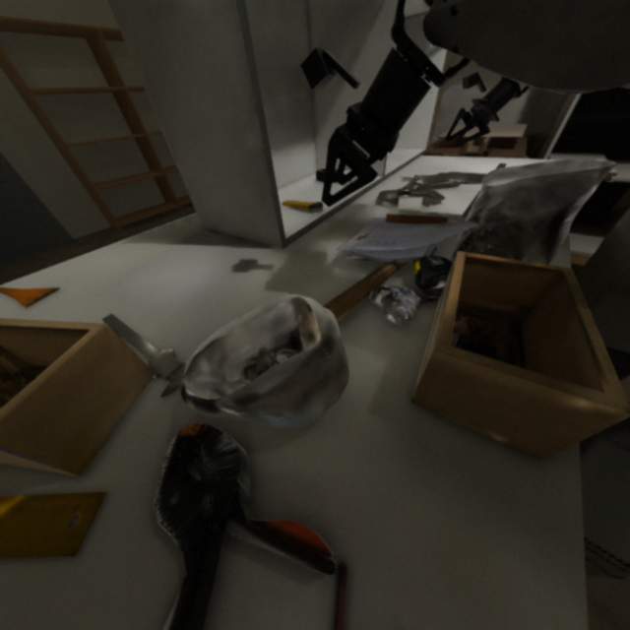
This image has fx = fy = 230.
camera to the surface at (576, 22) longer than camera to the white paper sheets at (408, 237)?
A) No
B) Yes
A

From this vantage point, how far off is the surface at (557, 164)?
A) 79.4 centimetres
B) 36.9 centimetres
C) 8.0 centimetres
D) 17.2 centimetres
B

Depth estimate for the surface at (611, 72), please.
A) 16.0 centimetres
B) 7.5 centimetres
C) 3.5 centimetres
A

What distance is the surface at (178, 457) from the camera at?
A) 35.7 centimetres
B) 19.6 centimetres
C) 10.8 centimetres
B

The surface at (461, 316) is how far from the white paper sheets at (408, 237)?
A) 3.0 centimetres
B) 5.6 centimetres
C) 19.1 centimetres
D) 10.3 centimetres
C

